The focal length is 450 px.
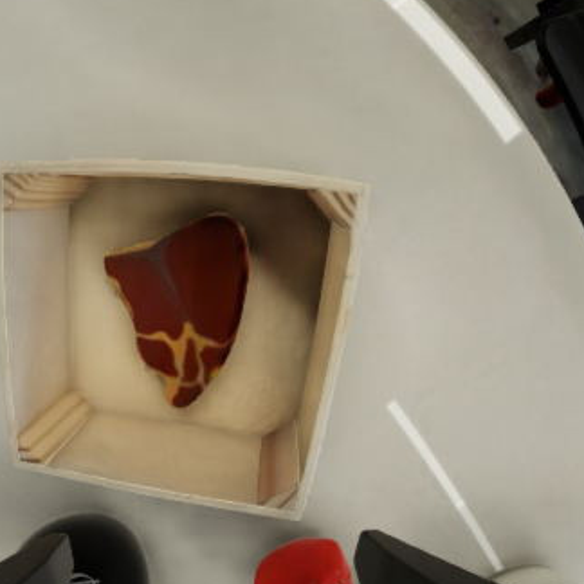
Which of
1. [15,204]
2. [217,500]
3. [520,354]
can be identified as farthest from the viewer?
[520,354]

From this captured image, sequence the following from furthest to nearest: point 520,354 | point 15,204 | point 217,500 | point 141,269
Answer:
point 520,354
point 141,269
point 217,500
point 15,204

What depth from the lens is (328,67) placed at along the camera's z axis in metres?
0.195

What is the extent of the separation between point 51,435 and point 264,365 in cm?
10.8

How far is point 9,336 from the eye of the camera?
0.503 ft

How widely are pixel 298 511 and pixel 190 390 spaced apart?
0.077 metres

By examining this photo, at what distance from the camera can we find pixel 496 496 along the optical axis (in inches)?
9.57

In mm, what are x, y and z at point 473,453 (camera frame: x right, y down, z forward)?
(108, 85, 236)

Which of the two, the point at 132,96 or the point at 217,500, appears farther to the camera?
the point at 132,96

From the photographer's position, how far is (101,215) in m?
0.201

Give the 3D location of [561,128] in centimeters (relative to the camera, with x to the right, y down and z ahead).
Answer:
(71.9, -45.5, 102.0)

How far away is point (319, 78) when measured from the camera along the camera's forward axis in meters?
0.196

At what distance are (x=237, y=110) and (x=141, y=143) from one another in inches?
1.84

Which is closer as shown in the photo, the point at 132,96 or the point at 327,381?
the point at 327,381

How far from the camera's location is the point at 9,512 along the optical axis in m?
0.241

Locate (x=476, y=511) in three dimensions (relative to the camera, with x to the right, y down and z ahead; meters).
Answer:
(0.122, 0.126, 0.245)

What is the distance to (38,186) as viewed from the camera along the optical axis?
0.149 metres

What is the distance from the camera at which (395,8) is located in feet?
0.622

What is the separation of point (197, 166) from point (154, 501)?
199mm

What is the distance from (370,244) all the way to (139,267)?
10.6cm

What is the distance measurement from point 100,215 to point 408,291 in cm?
15.1

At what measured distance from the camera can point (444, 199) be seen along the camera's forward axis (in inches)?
8.21
